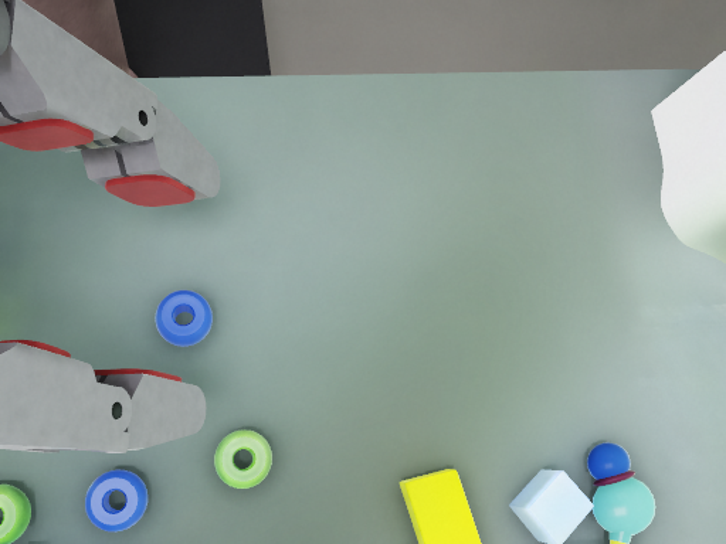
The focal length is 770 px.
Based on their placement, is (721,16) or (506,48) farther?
(721,16)

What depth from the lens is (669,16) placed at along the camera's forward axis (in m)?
1.433

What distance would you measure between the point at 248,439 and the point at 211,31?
0.741 m

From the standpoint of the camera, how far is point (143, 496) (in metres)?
0.366

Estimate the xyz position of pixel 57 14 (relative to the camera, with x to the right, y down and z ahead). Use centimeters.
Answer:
(-23.8, -20.1, 60.0)

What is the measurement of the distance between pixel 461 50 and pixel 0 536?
1.156 meters

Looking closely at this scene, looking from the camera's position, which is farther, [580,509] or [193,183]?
[580,509]

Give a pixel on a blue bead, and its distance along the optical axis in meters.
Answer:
(189, 299), 0.389 meters

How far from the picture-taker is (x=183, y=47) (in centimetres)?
97.9

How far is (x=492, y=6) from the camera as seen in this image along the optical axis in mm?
1366

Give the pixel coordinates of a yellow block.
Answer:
(445, 509)

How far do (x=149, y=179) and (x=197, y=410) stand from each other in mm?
93

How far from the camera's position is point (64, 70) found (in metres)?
0.247

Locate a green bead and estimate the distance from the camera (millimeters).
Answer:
[263, 469], 376 millimeters

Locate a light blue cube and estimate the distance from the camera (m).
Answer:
(565,510), 0.392 m

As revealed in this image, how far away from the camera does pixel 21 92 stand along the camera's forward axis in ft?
0.782

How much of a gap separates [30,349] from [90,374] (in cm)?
2.6

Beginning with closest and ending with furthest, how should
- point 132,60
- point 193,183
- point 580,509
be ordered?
point 193,183 < point 580,509 < point 132,60

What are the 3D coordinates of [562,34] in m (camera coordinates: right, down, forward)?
(0.357, -0.425, 1.379)

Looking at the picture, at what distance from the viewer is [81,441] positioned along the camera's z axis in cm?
24.1

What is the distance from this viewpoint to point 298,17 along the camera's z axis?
129.0cm
